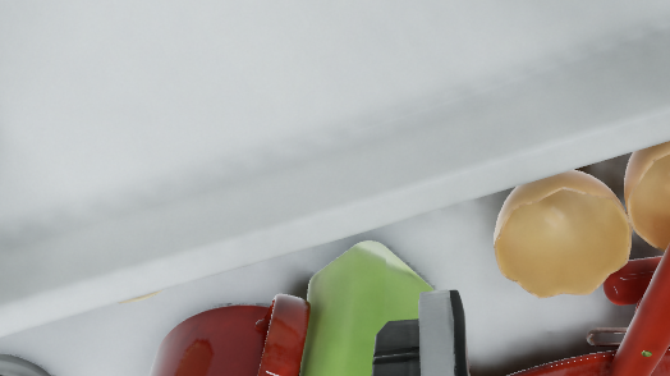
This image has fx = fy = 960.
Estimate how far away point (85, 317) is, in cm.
36.6
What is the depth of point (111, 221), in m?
0.322
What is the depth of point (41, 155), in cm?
31.3
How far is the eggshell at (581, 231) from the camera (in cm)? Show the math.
True size ≈ 4.5 cm
Edge pixels: (496, 257), (629, 217)
Apparent size = √((629 − 496)² + (257 − 217)²) = 139 px
Depth = focal length × true size ÷ apparent size = 960 × 4.5 ÷ 139 = 31.1 cm
